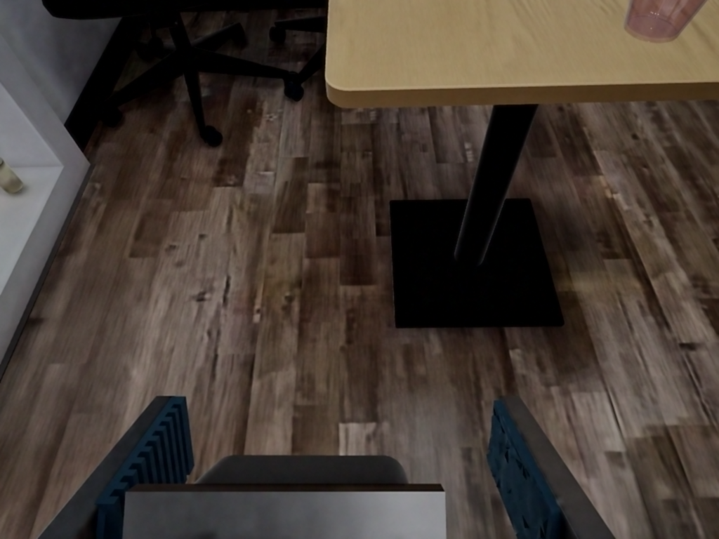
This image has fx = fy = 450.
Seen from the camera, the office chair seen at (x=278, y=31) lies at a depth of 6 ft.
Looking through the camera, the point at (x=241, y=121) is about 5 ft away.
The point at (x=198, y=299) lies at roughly 4 ft from the camera.
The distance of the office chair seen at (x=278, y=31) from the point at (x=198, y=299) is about 4 ft.
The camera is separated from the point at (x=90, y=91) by 5 ft.
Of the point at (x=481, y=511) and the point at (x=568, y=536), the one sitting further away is the point at (x=481, y=511).
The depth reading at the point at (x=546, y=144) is 5 ft.
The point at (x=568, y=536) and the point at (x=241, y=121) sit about 5 ft from each other.
